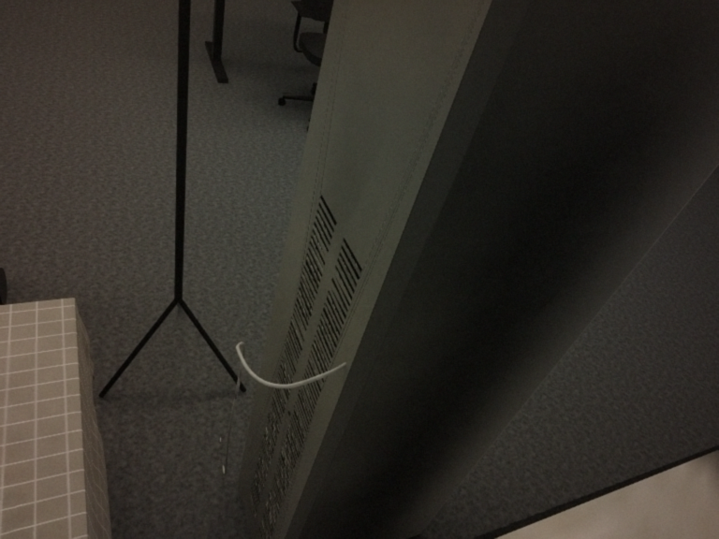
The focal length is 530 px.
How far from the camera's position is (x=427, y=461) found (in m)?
1.258

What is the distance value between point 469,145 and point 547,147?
11.4cm

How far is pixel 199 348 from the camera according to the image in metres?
2.067

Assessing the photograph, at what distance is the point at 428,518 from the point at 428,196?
4.424 ft

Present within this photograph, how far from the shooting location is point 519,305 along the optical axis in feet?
2.879

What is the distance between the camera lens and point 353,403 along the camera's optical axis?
0.902 metres

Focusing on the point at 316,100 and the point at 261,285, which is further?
the point at 261,285

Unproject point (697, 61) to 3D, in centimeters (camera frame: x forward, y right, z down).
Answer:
(61.8, 39.4, -24.3)

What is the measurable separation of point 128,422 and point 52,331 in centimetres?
79.2

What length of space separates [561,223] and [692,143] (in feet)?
0.678

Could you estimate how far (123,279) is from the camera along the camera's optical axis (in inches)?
87.86

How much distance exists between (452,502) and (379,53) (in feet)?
5.378

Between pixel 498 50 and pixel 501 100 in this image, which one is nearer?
pixel 498 50

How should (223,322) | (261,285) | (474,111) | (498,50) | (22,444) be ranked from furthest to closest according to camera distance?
(261,285) → (223,322) → (22,444) → (474,111) → (498,50)

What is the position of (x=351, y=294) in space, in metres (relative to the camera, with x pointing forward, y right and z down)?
(0.784, -0.012, 0.037)

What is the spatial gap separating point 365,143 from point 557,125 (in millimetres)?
238

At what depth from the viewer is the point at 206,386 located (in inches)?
76.90

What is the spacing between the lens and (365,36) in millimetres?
673

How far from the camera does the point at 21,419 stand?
3.131 feet

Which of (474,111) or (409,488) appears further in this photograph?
(409,488)

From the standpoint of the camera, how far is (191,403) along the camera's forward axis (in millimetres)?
1886

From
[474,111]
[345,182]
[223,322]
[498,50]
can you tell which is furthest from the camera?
[223,322]

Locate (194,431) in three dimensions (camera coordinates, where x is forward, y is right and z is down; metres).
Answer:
(1.812, -0.564, 0.554)
